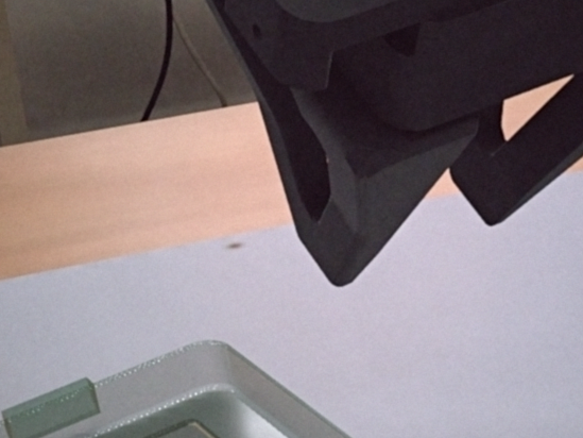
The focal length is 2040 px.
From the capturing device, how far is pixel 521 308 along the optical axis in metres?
0.480

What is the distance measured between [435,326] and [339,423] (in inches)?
1.61

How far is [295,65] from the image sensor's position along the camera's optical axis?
0.268 meters

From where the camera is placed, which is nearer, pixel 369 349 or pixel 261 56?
pixel 261 56

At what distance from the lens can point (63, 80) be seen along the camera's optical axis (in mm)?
2040

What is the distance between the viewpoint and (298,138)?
1.145 feet

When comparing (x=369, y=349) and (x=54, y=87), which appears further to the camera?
(x=54, y=87)

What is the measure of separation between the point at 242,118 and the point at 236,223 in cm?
5.7

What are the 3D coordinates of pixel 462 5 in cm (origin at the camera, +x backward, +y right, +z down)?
(-27.4, 2.3, -2.9)

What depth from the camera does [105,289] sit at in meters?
0.500

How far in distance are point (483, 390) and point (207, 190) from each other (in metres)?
0.145

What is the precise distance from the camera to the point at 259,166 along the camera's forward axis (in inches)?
22.99

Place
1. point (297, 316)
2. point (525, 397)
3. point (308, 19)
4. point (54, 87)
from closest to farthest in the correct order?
point (308, 19) < point (525, 397) < point (297, 316) < point (54, 87)

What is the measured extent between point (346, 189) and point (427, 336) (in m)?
0.167

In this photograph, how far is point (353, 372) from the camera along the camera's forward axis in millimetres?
465

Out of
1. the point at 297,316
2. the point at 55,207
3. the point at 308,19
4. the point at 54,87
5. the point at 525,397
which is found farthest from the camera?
the point at 54,87

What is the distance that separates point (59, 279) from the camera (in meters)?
0.505

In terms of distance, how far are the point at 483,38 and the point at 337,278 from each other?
0.086 metres

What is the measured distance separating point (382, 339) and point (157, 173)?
0.434 ft

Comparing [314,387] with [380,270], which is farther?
[380,270]

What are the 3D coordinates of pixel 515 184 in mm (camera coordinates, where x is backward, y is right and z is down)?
(-361, 40, -6)

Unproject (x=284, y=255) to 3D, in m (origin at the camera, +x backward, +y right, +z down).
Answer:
(-0.506, -0.002, 0.009)

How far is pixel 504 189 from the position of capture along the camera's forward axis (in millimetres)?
365
